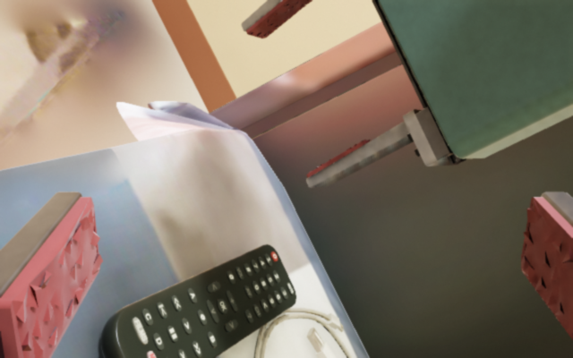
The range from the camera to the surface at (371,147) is 0.305 m.
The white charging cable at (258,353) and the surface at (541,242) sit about 0.360 m from each other.
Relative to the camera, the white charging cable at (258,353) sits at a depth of 0.453 m.
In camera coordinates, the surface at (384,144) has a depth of 0.300 m.
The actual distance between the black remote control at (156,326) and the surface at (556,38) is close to 0.253 m.
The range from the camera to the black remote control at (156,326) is 0.353 m.
